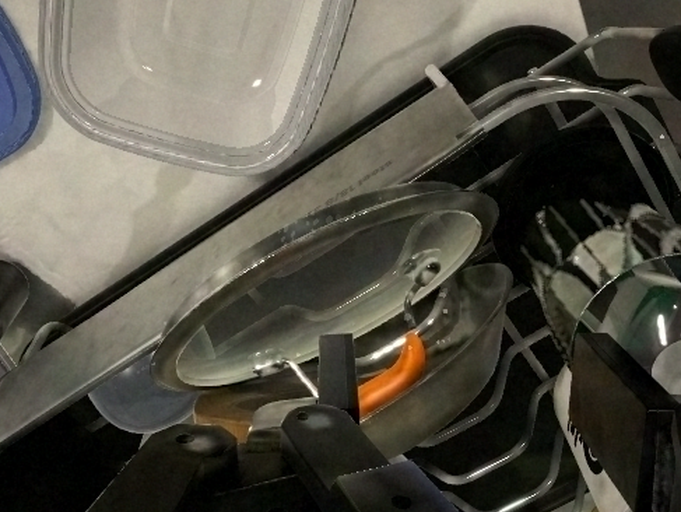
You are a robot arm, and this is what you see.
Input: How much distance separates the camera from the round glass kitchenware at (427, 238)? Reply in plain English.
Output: 10.4 inches from the camera.
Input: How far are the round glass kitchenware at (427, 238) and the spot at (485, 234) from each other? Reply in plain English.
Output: ~2.0 inches
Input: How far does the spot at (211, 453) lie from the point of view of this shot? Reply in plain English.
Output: That's 4.3 inches.
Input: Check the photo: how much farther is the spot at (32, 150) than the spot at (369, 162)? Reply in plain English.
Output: The gap is 3.6 inches.
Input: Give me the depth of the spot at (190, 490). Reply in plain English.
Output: Maybe 4.1 inches.
